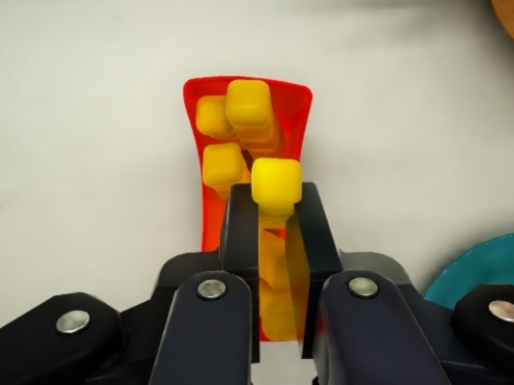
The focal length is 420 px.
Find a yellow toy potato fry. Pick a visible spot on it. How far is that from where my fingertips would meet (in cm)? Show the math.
Where the fingertips would meet: pixel (274, 214), depth ≈ 10.8 cm
Yellow toy potato fry: pixel (278, 187), depth ≈ 9.2 cm
Forward = object depth - fingertip depth = 9.2 - 10.8 = -1.6 cm
Right of the fingertips ≈ 0.0 cm
Down from the fingertips ≈ -0.7 cm
Straight-line distance = sqrt(forward^2 + right^2 + down^2) = sqrt((-1.6)^2 + 0.0^2 + (-0.7)^2) = 1.7 cm
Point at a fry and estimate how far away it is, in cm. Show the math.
Location: (251, 96)
Edge pixels: (233, 128), (273, 114)
Apparent span = sqrt((273 - 233)^2 + (128 - 114)^2) = 42 px
Actual span ≈ 1.2 cm
Distance = focal length * actual span / apparent span = 420 * 1.2 / 42 = 12.0 cm
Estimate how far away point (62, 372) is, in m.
0.051
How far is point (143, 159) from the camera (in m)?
0.188
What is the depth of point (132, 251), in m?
0.190
